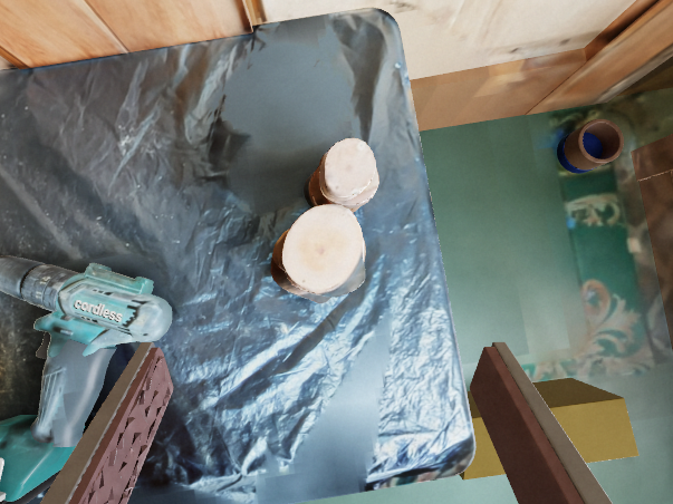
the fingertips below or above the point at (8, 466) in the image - Above
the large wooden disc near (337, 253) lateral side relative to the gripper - Right
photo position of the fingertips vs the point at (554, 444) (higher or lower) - Higher
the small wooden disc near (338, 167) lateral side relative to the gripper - Right
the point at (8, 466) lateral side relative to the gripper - Left
